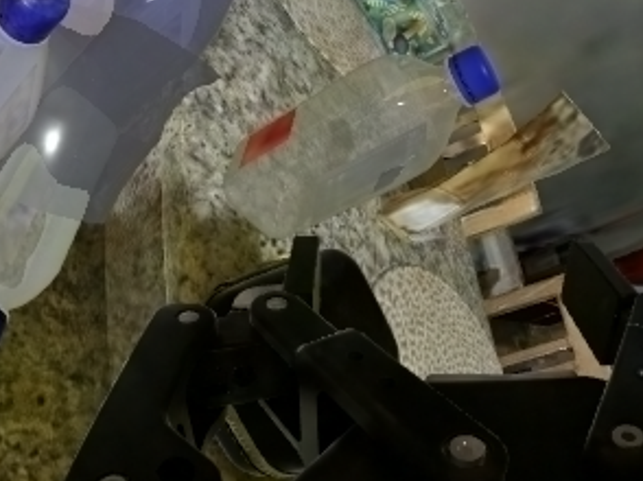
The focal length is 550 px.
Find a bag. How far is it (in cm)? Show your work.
Position in the image: (554, 147)
Edges: (407, 231), (588, 118)
Apparent size = sqrt((588 - 407)^2 + (231 - 118)^2) = 213 px
True size: about 22.0 cm
Depth = focal length * true size / apparent size = 550 * 22.0 / 213 = 56.8 cm
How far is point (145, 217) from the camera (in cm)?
35.9
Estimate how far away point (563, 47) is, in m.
1.339
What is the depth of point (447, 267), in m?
0.642
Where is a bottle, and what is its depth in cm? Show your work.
Position in the image: (267, 184)
Edges: (229, 201), (456, 87)
Apparent size = sqrt((456 - 229)^2 + (201 - 87)^2) = 254 px
True size: about 15.4 cm
Depth = focal length * true size / apparent size = 550 * 15.4 / 254 = 33.3 cm
